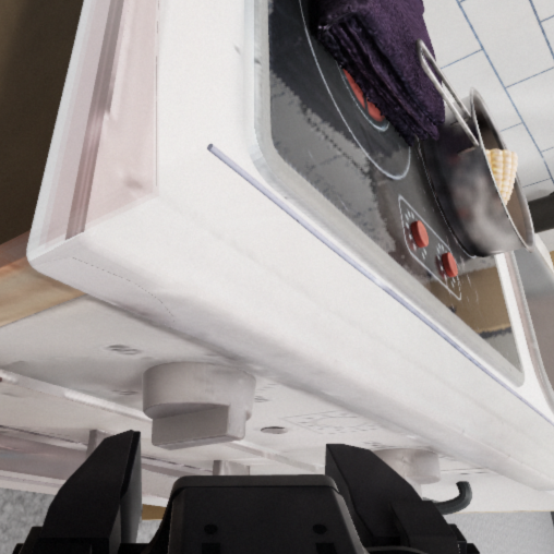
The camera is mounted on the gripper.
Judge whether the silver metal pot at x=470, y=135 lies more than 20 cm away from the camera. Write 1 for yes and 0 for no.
1
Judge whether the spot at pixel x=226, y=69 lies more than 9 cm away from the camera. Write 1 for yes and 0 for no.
1
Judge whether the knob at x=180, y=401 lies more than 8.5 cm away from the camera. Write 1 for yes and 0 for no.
1
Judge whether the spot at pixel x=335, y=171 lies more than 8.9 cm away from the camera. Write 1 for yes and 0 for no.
1
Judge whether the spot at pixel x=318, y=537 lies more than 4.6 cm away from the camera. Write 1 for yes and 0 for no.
1
